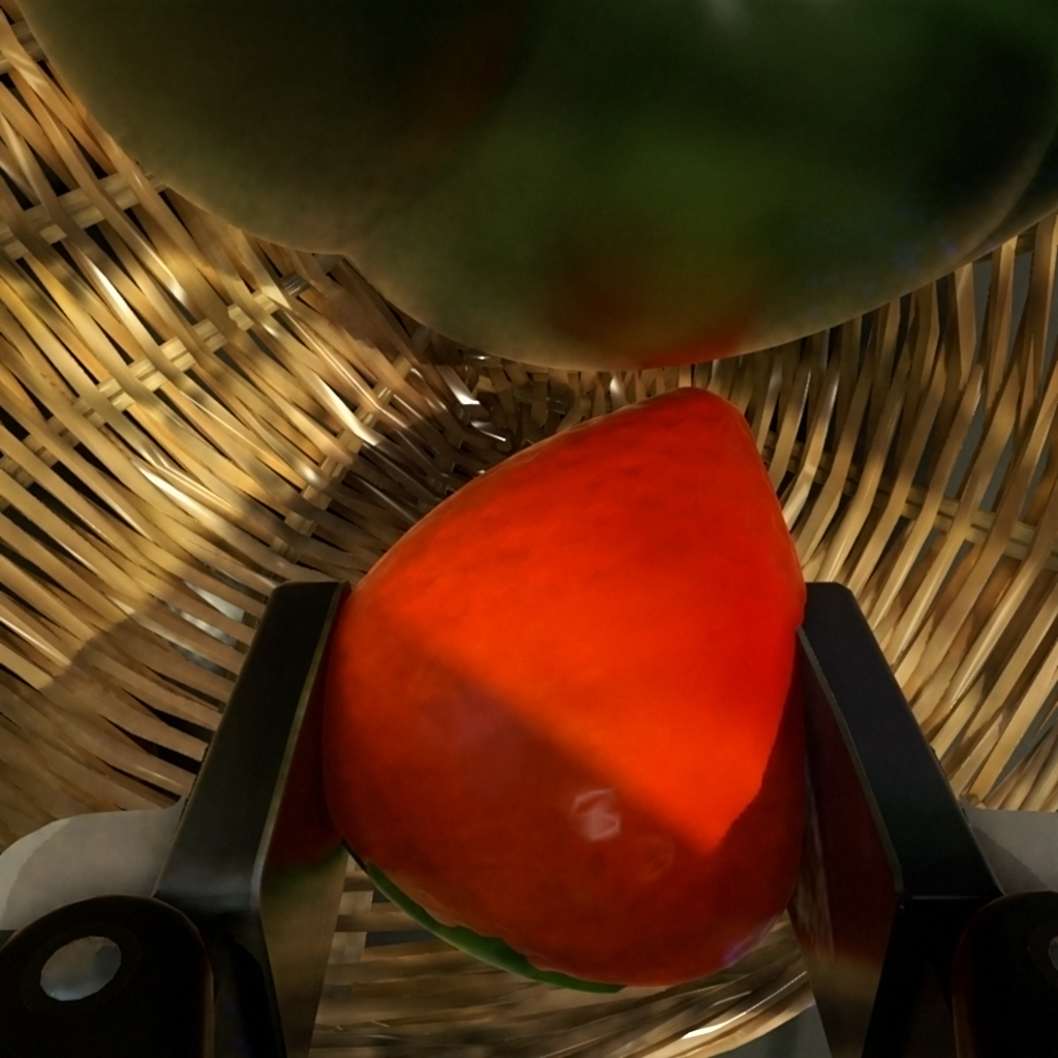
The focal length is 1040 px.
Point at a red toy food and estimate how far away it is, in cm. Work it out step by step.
Location: (639, 641)
Edge pixels: (561, 987), (564, 429)
Size in the image = √((564 - 561)² + (987 - 429)²) = 558 px
Real size ≈ 4.4 cm
Depth = focal length · real size / size in the image = 1040 · 4.4 / 558 = 8.2 cm
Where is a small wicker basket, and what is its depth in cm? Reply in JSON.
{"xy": [424, 396], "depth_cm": 14.1}
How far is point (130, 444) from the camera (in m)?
0.141
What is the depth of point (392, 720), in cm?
7.6
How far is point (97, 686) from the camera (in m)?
0.124
